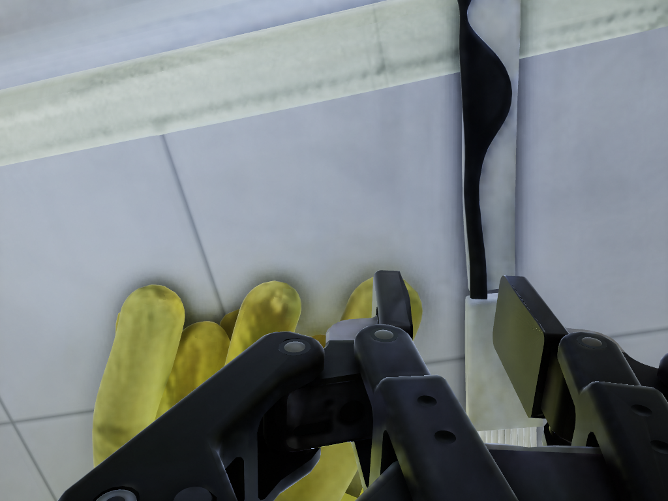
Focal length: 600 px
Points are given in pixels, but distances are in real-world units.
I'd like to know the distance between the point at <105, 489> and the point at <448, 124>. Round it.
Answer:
15 centimetres
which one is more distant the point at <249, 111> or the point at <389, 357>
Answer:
the point at <249, 111>
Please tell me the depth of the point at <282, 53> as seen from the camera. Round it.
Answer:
19 centimetres
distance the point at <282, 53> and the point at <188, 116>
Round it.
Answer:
4 centimetres
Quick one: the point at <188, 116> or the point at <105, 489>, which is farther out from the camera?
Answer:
the point at <188, 116>
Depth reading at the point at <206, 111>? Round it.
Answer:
20 centimetres
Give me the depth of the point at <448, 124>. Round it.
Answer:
20 centimetres
